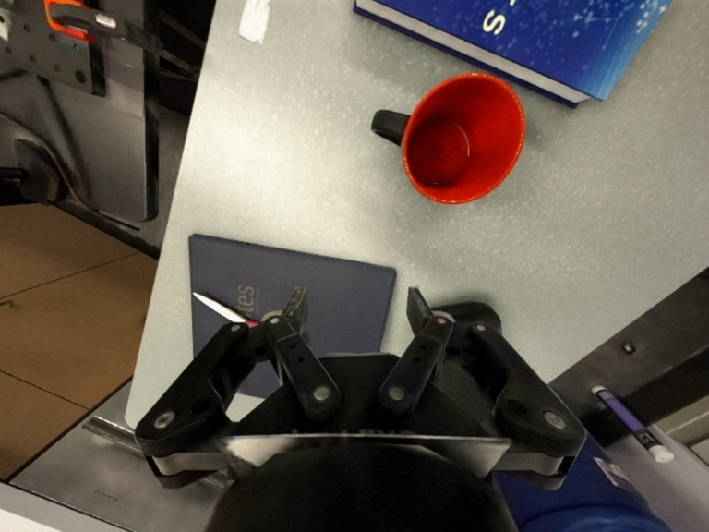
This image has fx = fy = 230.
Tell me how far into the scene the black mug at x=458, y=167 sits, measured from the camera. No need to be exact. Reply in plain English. 10 inches from the camera.
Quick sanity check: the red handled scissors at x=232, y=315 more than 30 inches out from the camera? No
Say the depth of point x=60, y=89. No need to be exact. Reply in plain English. Close to 10 inches.
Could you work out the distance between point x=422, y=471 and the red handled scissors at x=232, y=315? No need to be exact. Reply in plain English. Around 14 inches, point to point.
